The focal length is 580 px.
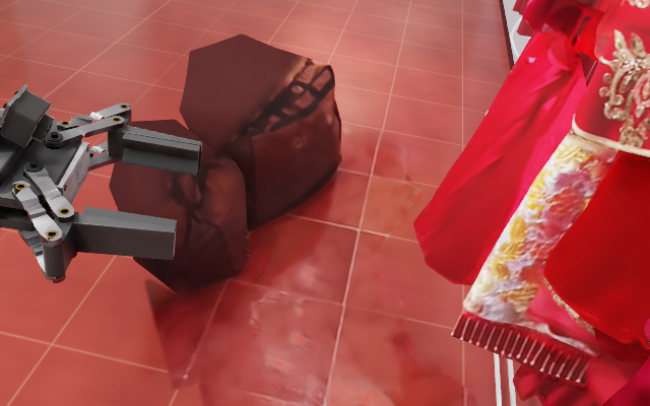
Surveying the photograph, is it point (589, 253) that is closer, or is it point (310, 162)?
point (589, 253)

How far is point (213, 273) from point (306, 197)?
1.919 feet

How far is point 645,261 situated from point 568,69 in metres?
0.267

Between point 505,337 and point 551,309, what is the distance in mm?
108

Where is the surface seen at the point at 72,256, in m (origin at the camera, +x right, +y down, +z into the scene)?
(-0.149, 0.031, 0.341)

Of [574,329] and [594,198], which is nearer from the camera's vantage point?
[594,198]

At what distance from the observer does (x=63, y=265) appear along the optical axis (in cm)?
32.7

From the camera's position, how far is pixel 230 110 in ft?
6.399

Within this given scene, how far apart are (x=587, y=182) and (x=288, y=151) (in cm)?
148.6

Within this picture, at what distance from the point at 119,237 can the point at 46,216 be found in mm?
41

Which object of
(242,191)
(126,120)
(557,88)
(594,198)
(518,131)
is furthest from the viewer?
(242,191)

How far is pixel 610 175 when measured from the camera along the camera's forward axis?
2.276 feet

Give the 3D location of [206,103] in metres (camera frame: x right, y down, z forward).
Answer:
(-0.390, -0.330, 1.910)

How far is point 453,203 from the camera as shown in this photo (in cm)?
98.2

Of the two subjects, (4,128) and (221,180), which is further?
(221,180)

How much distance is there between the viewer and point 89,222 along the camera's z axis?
1.095ft

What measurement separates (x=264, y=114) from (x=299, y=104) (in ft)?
0.511

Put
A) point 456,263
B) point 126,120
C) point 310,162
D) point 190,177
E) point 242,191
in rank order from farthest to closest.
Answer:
1. point 310,162
2. point 242,191
3. point 190,177
4. point 456,263
5. point 126,120

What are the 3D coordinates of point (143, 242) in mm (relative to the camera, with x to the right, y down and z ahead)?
(-108, 23, 345)

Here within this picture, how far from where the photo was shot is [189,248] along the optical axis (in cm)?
173.8

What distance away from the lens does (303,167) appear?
7.432 ft

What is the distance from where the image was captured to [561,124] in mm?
761

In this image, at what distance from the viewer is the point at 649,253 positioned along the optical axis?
686mm
